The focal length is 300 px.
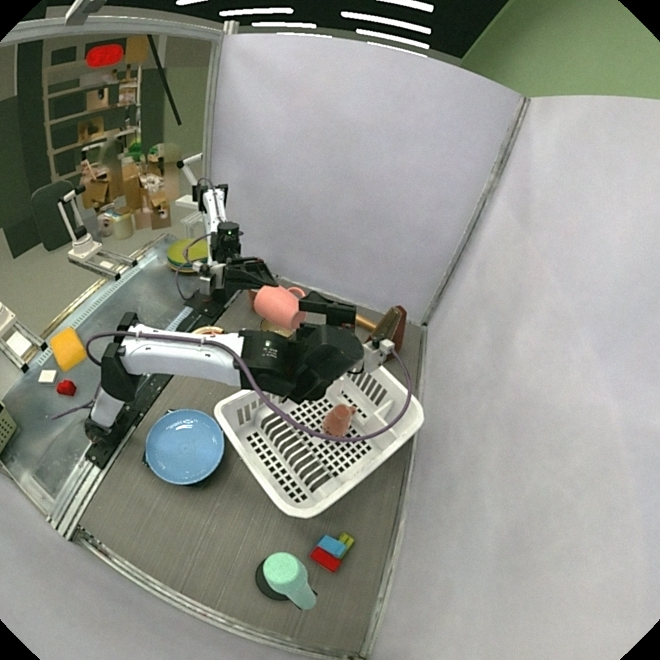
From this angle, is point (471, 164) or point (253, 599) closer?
point (253, 599)

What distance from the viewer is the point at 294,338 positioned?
996mm

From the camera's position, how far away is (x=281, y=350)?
0.413 meters

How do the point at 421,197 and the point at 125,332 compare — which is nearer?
the point at 125,332

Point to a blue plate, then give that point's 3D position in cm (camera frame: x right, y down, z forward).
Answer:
(181, 453), at (-35.3, 29.4, 61.7)

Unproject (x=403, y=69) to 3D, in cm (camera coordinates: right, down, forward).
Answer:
(22.3, -79.0, 65.8)

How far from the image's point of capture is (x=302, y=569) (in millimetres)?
245

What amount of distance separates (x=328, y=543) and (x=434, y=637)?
306mm

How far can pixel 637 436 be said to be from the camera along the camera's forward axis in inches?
6.65

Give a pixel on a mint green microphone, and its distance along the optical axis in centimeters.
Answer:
[279, 574], 23.1 centimeters

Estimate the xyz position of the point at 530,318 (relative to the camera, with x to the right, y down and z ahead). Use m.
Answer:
(0.360, -0.022, 0.461)

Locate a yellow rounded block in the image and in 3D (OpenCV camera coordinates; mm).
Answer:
(66,350), at (-839, 64, 703)

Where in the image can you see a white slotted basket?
[381,446]

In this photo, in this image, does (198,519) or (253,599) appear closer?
(253,599)

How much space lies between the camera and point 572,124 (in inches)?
14.43

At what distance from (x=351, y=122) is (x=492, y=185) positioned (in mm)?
498

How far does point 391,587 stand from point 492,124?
1305 mm

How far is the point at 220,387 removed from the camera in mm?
808

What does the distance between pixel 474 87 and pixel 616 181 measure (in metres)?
0.639

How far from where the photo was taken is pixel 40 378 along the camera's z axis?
0.622 meters

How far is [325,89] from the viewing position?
0.761 metres
